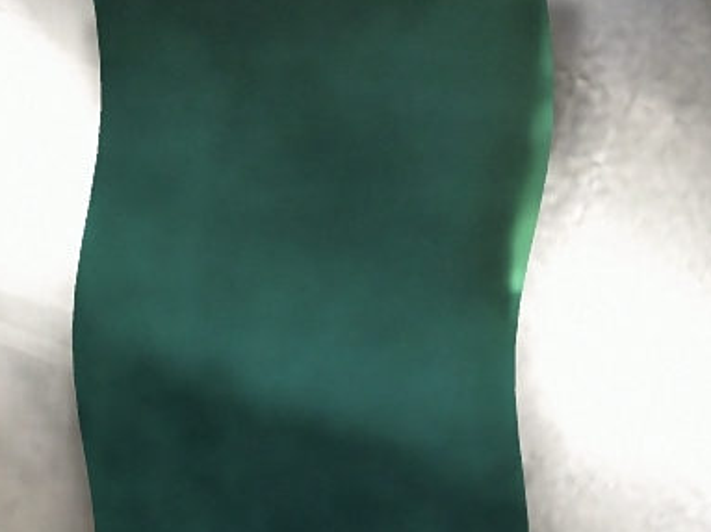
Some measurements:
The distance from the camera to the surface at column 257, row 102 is 12.1 cm.
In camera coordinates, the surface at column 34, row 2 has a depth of 13.1 cm.
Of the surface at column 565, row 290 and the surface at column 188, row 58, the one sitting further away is the surface at column 565, row 290.
